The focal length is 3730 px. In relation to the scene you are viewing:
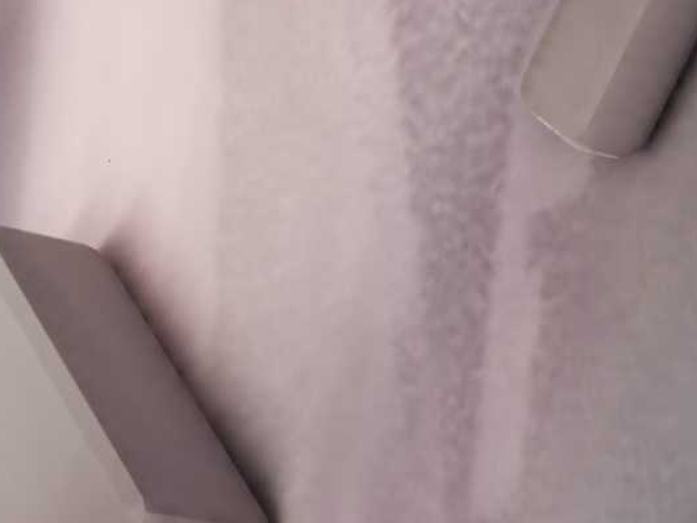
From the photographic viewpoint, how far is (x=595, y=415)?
2.164 ft

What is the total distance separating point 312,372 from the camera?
2.370 ft

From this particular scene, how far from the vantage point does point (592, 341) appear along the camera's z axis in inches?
26.13

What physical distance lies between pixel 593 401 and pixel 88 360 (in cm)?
12.0

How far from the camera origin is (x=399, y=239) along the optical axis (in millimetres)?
710

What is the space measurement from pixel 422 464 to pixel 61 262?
0.108m

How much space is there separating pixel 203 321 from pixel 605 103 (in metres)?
0.133

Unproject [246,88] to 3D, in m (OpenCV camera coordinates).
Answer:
(-0.021, -0.035, 0.755)

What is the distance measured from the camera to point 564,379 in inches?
26.27

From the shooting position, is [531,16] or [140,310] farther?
[140,310]

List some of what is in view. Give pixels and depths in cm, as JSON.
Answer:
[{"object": "rectangular block", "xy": [45, 423], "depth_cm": 72.9}]

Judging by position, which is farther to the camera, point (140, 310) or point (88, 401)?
point (140, 310)

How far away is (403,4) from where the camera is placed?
721 mm

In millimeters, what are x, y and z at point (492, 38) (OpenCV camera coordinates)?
(27, -42, 699)

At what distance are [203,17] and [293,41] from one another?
0.105ft

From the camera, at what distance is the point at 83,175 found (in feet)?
2.604

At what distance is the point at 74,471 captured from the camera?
0.719 m
